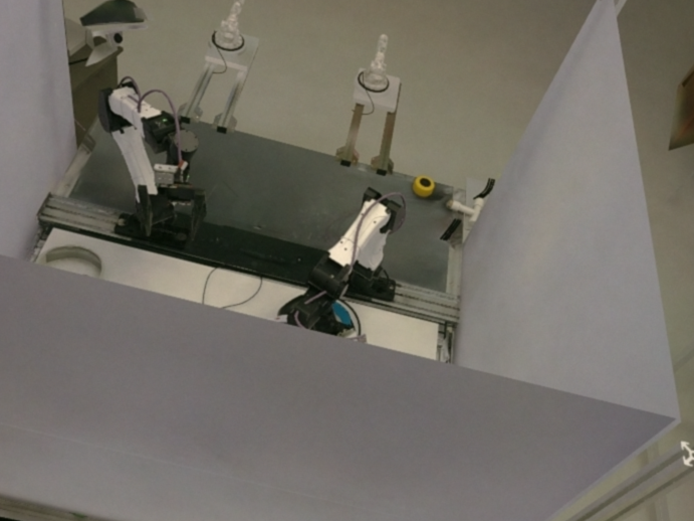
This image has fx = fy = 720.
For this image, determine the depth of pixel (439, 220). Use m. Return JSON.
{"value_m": 2.31}
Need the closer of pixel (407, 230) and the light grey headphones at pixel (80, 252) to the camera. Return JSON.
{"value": "light grey headphones at pixel (80, 252)"}
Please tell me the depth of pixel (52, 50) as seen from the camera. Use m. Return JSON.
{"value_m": 1.81}
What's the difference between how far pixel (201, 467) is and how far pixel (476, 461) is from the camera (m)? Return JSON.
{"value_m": 0.17}
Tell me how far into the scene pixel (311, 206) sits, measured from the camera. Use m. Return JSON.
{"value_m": 2.22}
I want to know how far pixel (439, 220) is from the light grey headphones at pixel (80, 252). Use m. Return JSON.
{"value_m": 1.08}
